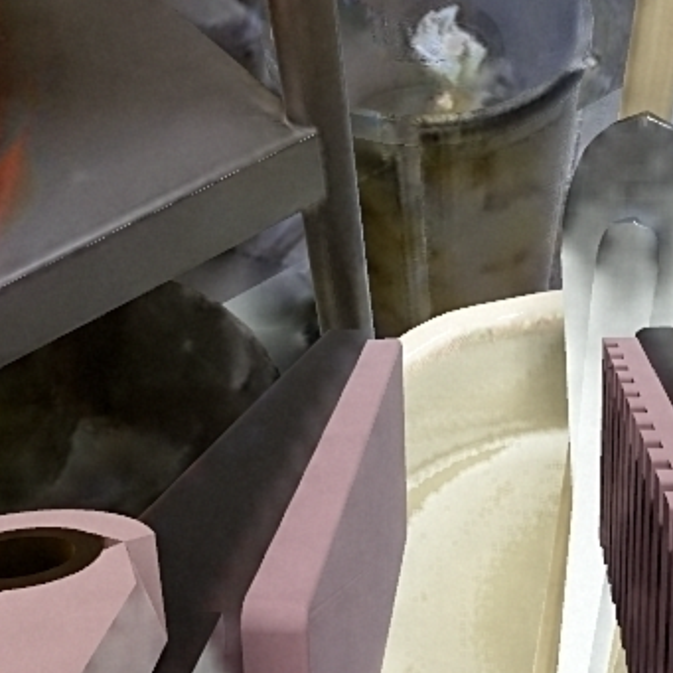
- measured depth of point (265, 40): 87.8 cm
- distance from point (372, 662) to the silver utensil near (616, 287): 8.3 cm
- sensor-to-point (336, 636) distance: 6.2 cm
- depth order point (243, 514) vs the silver utensil near (616, 287) - farther: the silver utensil near (616, 287)
- point (427, 312)-point (372, 662) closer to camera: point (372, 662)
- point (616, 188) depth: 14.7 cm
- Euclidean distance point (308, 622) to point (616, 188): 10.5 cm
